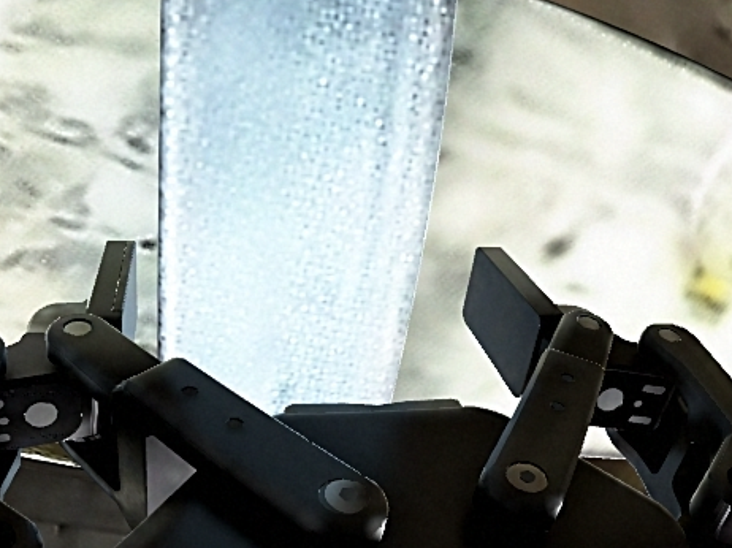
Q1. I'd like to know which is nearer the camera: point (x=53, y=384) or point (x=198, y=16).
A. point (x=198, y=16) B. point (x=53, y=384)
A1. B

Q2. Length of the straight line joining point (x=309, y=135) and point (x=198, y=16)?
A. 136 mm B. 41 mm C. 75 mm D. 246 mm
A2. B

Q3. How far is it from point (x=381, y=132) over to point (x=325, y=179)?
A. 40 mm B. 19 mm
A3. B

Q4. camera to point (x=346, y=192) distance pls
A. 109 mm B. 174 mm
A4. B

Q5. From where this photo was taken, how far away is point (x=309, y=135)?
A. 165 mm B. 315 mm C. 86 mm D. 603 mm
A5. A

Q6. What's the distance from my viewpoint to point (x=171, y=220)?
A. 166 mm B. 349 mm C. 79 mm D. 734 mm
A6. A

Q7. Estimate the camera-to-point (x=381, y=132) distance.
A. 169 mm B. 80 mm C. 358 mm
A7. A

